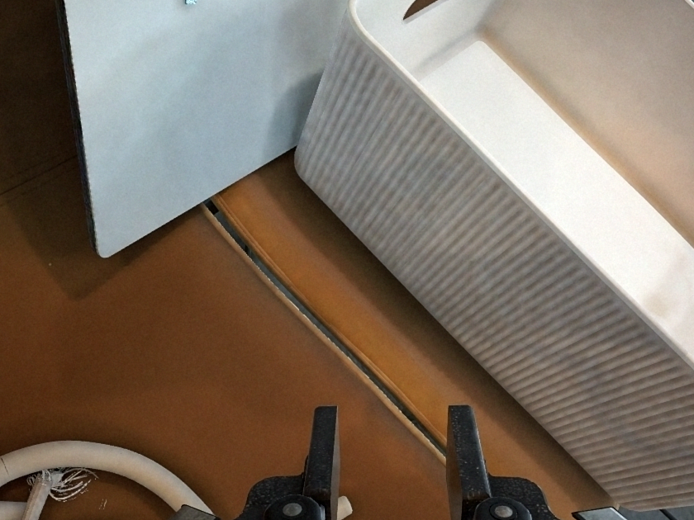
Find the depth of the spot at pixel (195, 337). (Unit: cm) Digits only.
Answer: 43.0
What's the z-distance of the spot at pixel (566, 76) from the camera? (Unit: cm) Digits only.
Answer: 61.7
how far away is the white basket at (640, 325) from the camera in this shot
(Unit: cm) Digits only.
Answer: 36.2
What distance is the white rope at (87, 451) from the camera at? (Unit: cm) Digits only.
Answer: 37.3
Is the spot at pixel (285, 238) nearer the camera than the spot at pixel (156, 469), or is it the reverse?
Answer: spot at pixel (156, 469)
